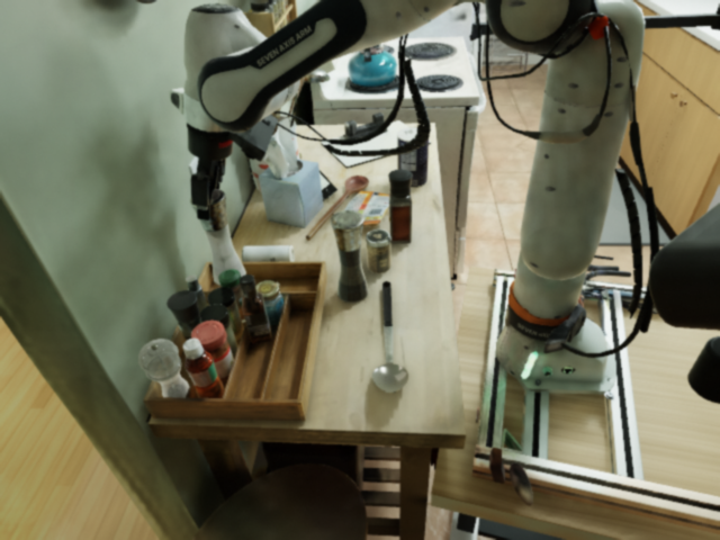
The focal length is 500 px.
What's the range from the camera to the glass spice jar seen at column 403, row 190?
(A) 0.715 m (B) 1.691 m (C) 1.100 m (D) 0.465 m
(C) 1.100 m
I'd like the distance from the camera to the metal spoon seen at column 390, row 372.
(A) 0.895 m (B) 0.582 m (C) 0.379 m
(A) 0.895 m
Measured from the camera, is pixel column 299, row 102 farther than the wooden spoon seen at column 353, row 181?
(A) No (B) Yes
(B) Yes
